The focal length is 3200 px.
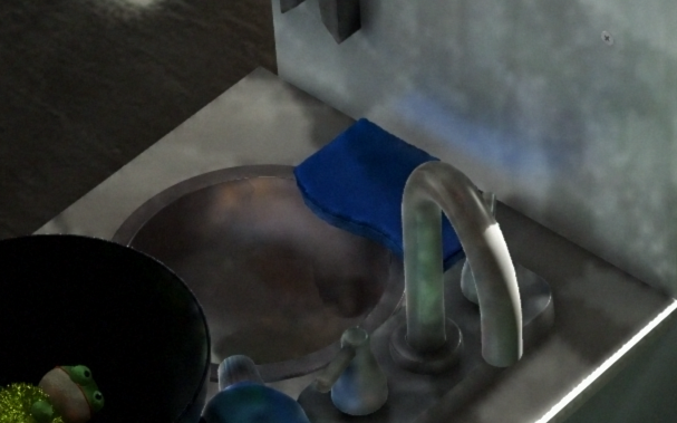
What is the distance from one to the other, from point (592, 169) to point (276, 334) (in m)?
0.211

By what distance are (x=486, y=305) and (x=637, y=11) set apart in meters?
0.174

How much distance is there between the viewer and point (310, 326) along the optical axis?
5.736 feet

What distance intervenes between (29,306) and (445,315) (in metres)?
0.212

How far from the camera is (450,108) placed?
1713 millimetres

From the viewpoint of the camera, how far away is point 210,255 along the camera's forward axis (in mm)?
1761

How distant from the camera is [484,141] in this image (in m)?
1.707

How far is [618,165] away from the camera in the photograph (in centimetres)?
163.6

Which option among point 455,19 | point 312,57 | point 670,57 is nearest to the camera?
point 670,57

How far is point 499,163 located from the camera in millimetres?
1709

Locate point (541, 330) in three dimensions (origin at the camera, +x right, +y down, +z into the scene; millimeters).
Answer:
(104, 61, 1646)

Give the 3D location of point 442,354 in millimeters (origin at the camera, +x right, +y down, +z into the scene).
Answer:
(52, 72, 1610)

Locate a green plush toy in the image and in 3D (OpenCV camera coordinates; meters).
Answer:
[63, 388], at (-0.132, 0.085, 1.541)

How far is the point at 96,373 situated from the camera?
1.602 m

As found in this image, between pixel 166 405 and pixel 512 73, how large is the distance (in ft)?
0.835

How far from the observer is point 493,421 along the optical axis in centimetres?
160.8

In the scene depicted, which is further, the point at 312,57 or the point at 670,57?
the point at 312,57

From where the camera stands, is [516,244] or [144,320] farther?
[516,244]
